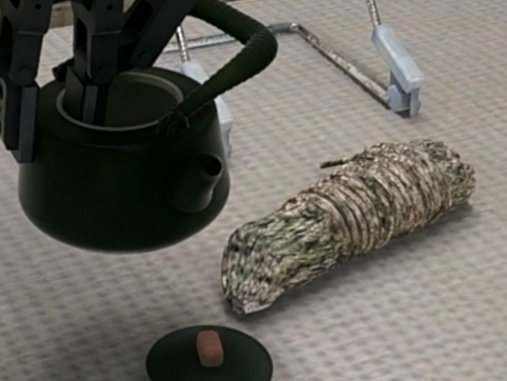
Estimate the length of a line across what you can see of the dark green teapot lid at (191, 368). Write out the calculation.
Actual size: about 6.1 cm
Edges: (145, 368), (273, 368)
Size in pixels = 273 - 145 = 128 px
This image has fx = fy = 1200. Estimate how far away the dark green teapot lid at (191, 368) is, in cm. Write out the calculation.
Depth = focal length * actual size / size in pixels = 1200 * 6.1 / 128 = 57.2 cm
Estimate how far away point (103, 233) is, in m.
0.52
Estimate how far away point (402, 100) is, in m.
0.81
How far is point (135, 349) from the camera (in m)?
0.60
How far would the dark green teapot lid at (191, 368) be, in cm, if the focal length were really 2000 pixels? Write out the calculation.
Depth = focal length * actual size / size in pixels = 2000 * 6.1 / 128 = 95.3 cm
